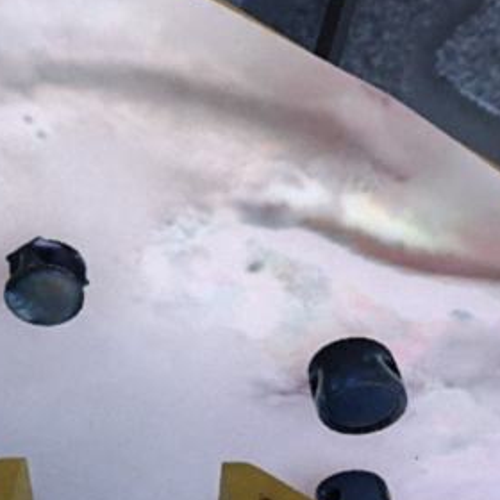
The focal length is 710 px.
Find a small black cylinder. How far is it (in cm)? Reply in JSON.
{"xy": [50, 284], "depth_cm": 11.4}
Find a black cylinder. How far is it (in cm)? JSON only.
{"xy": [361, 359], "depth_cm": 12.8}
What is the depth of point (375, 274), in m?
0.12
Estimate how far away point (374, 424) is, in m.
0.13
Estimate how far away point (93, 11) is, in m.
0.10
